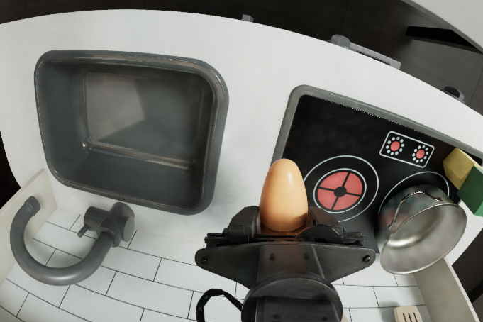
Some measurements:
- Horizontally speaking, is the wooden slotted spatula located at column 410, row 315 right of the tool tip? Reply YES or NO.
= YES
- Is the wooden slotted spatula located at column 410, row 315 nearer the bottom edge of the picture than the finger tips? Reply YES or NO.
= YES
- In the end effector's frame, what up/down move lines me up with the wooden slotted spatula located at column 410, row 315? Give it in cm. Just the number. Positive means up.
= -16.0
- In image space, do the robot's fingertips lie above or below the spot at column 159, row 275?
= above
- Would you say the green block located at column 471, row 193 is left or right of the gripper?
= right
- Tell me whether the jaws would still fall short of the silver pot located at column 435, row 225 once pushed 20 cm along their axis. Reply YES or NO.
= NO
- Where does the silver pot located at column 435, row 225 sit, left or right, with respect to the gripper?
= right
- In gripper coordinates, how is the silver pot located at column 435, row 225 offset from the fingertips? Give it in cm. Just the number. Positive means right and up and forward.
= (22.1, -5.3, 9.6)
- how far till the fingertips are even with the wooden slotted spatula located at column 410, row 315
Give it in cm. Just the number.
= 4.1
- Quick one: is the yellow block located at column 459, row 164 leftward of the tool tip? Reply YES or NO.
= NO
